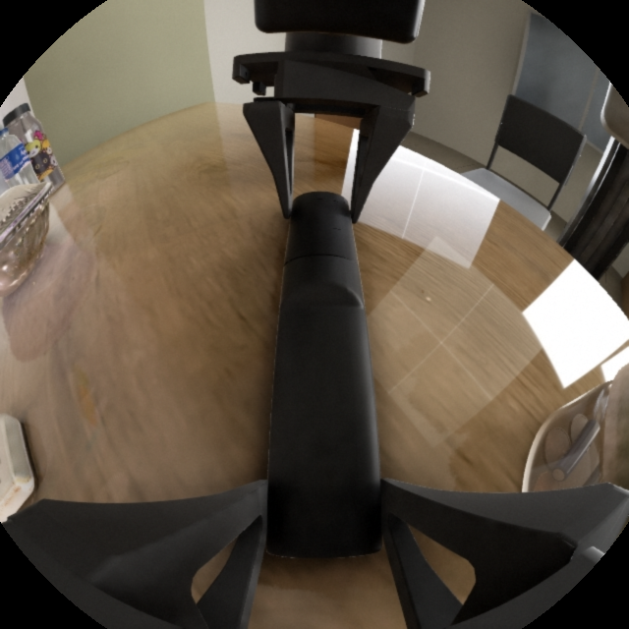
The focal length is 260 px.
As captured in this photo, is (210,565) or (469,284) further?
(469,284)

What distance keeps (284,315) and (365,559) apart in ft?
0.355

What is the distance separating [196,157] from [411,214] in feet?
0.889

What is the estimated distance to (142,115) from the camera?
0.557 meters

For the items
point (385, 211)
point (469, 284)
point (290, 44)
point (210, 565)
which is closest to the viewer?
point (210, 565)

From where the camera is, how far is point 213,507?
3.8 centimetres

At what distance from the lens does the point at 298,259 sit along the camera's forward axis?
12.9 centimetres

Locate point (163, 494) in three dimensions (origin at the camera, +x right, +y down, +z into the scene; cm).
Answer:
(-6.2, 7.4, 7.5)

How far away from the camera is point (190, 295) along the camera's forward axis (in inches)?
5.29

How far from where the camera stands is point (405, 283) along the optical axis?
0.139 meters

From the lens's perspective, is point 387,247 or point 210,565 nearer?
point 210,565

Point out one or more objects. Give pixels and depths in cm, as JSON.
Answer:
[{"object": "black battery cover", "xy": [323, 219], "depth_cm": 14.7}, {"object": "glass dish", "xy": [28, 244], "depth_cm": 13.4}]

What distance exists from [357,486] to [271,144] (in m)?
0.157

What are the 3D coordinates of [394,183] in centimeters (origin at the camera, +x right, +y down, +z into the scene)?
(7.4, -12.2, 21.2)

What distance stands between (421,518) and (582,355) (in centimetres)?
17.4

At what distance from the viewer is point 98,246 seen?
168 millimetres

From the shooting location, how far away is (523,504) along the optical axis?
2.3 centimetres

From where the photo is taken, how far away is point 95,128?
1.548 feet
